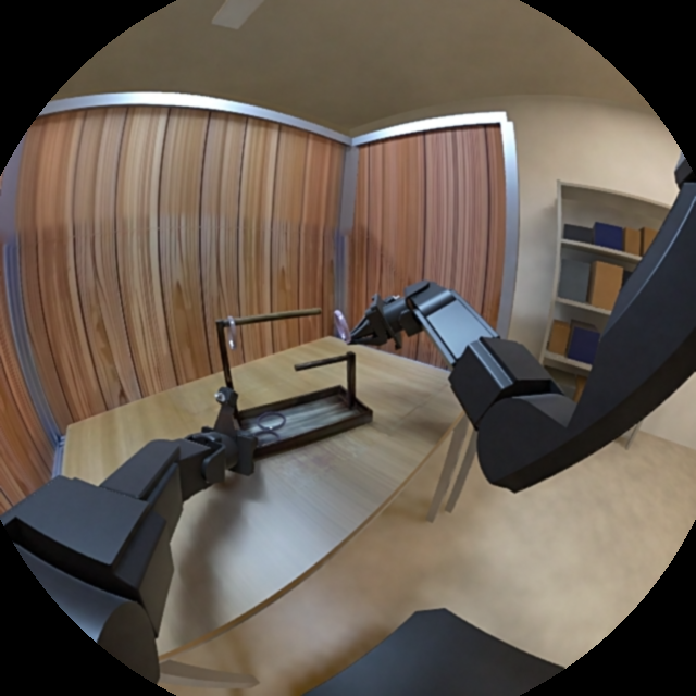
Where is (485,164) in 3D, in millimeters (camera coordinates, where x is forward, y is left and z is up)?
(633, -439, 585)

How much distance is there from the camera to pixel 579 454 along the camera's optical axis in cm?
15.2

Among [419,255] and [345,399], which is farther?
[419,255]

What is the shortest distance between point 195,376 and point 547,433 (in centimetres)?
92.3

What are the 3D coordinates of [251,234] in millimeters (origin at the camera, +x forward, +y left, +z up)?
(786, 316, 374)

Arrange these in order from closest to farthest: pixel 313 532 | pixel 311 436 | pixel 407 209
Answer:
pixel 313 532 < pixel 311 436 < pixel 407 209

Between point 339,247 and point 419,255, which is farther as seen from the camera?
point 339,247

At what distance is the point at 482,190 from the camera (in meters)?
0.674

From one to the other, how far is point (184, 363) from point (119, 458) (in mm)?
399

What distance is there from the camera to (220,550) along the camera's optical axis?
10.96 inches

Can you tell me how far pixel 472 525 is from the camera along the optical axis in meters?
0.966

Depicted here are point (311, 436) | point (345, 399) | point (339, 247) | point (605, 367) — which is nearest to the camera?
point (605, 367)

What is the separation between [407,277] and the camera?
953mm

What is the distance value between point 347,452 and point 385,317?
0.278 meters

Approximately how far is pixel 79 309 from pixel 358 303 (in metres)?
1.031

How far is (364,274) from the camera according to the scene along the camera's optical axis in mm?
1079

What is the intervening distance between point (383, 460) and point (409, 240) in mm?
755

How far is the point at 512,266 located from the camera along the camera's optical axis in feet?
2.217

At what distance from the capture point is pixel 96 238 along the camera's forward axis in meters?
0.428

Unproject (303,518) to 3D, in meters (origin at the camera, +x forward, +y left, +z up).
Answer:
(0.357, 0.069, -0.267)

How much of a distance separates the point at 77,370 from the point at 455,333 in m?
0.920

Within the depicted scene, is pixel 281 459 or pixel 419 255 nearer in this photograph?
pixel 281 459

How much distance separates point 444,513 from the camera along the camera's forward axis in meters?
1.059
